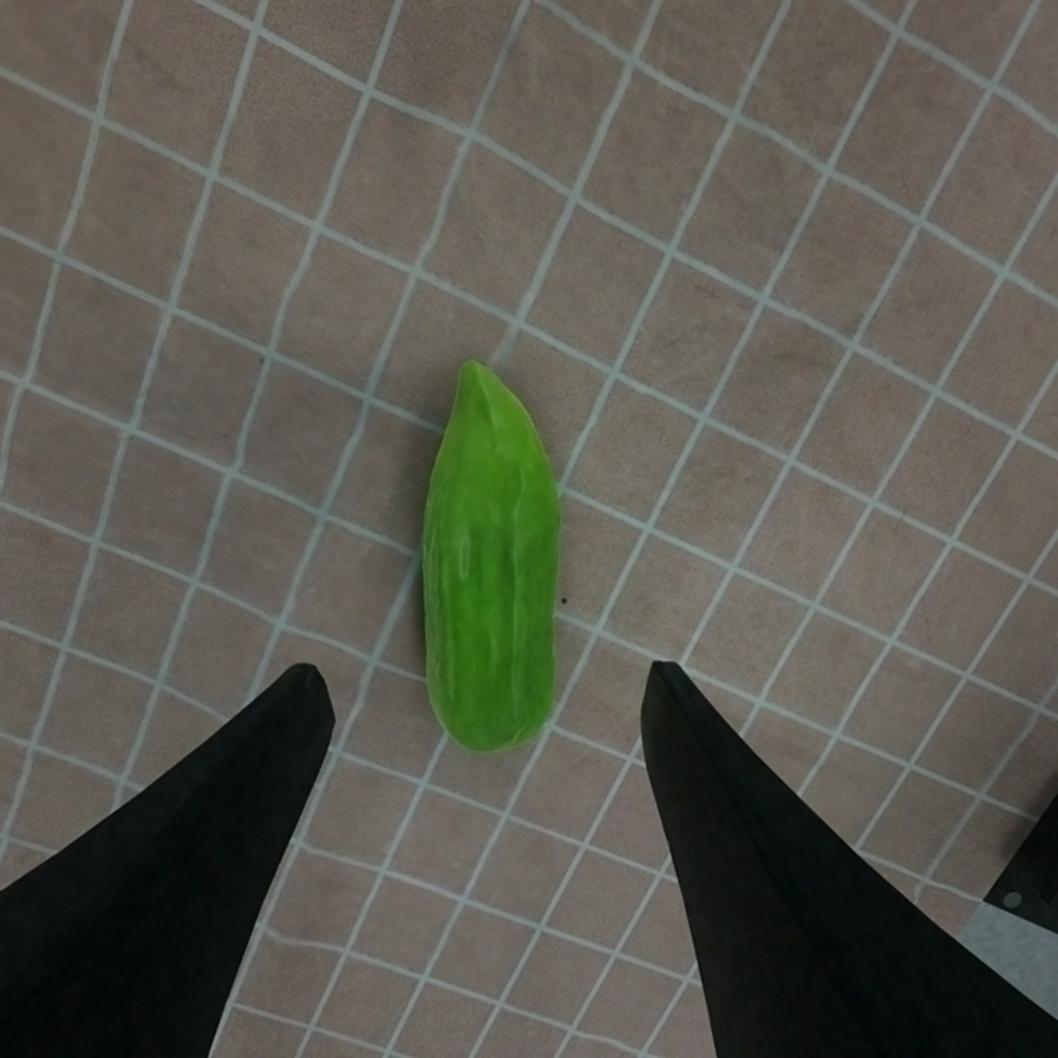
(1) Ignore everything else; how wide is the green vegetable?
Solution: 4.3 centimetres
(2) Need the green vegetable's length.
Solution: 11.6 centimetres
